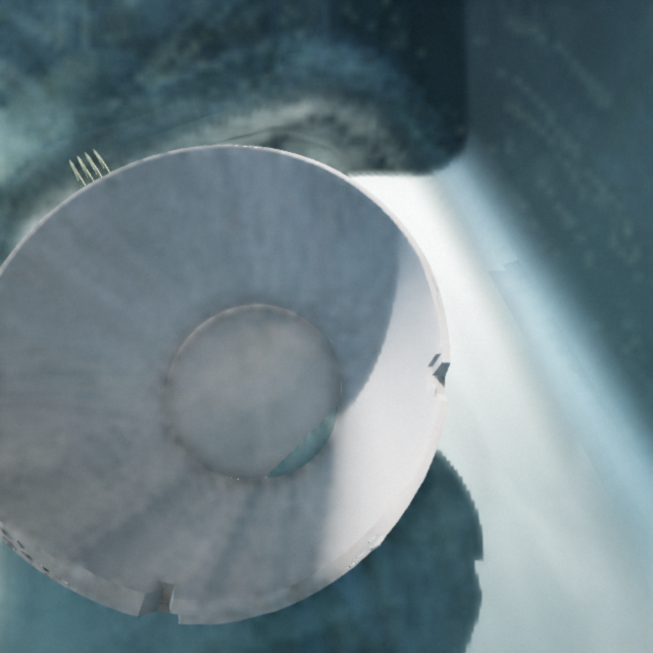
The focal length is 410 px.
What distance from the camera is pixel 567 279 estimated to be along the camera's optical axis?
0.562 ft

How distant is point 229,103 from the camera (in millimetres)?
314

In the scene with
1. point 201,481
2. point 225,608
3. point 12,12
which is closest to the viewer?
point 225,608

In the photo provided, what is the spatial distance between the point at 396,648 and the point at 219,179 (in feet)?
0.64

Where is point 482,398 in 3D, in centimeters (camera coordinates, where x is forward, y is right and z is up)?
(18.8, 7.2, -3.3)

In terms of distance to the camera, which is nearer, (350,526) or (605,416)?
(350,526)

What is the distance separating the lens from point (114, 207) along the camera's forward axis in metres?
0.16

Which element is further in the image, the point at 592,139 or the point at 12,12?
the point at 12,12

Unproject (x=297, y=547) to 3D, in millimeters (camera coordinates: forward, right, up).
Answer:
(134, -10, -73)

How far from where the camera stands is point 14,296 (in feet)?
0.48

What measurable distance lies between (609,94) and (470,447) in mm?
139

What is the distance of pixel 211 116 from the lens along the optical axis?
0.32 m

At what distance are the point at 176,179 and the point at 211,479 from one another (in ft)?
0.44

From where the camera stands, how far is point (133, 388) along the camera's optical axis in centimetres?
19.2

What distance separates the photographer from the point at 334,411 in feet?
0.65

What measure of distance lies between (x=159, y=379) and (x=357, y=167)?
18.2 cm

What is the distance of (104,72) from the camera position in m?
0.29
